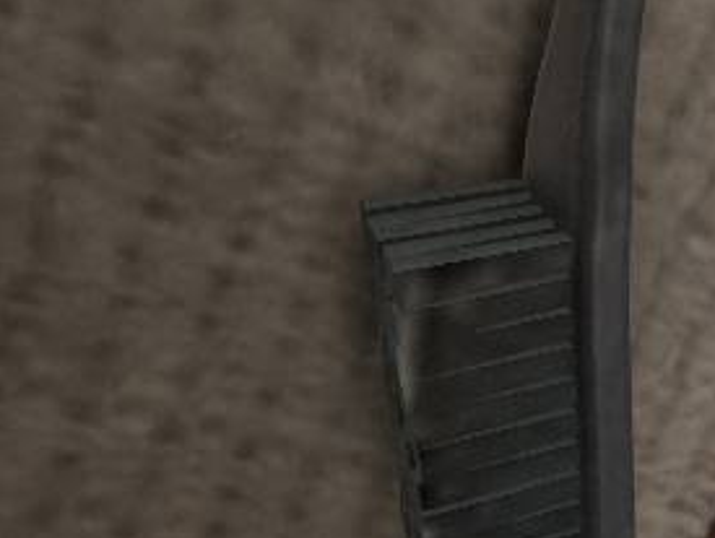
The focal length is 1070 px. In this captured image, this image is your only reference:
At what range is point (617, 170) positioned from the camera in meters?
0.126

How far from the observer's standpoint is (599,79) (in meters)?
0.125

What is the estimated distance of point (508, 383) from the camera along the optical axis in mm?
136

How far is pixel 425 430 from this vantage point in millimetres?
135

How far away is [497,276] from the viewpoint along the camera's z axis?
12.9 cm

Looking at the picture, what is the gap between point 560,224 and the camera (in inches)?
5.23

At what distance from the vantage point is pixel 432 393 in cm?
13.4

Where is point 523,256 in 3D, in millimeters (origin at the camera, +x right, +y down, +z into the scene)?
(20, -2, 129)

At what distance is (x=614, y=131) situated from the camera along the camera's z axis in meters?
0.126

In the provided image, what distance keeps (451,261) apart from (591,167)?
0.020m

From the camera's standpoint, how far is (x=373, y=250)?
0.470 ft

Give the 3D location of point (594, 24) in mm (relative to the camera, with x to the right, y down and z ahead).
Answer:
(28, -29, 124)

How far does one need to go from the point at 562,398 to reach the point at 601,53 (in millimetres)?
45

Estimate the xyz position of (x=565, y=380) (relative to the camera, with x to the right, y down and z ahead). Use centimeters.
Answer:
(2.7, 1.5, 13.8)
